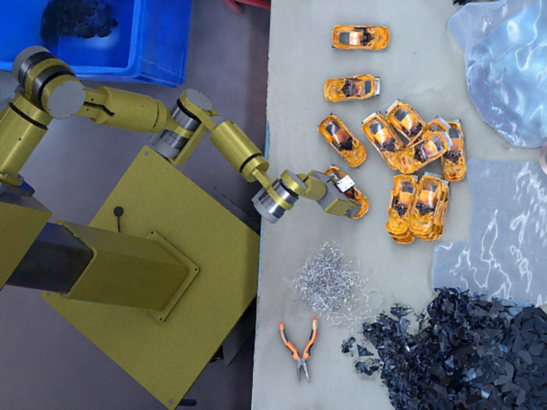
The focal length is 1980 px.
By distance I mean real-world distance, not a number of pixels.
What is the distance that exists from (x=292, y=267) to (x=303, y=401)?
1.013 feet

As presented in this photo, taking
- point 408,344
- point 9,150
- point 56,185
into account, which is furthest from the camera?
point 56,185

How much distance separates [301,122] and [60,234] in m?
0.615

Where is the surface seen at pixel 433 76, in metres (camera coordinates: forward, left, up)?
(4.480, -0.363, 0.291)

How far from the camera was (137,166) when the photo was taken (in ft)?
17.067

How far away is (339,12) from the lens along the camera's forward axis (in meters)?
4.586

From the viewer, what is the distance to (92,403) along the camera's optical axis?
5495 mm

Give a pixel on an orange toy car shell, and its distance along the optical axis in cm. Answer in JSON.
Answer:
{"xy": [344, 33], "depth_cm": 455.7}

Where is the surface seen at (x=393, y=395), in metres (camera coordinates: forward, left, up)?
(4.425, -0.268, -0.427)

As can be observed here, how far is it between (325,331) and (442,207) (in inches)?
15.72

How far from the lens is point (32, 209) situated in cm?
423.0

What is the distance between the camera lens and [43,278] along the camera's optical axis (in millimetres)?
4506

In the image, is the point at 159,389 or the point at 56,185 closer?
the point at 159,389

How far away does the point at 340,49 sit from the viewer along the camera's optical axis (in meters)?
4.575

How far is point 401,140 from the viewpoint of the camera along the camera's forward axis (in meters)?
4.477

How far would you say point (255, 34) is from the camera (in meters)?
5.430

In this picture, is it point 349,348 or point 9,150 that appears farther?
point 349,348

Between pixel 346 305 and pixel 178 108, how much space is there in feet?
2.017
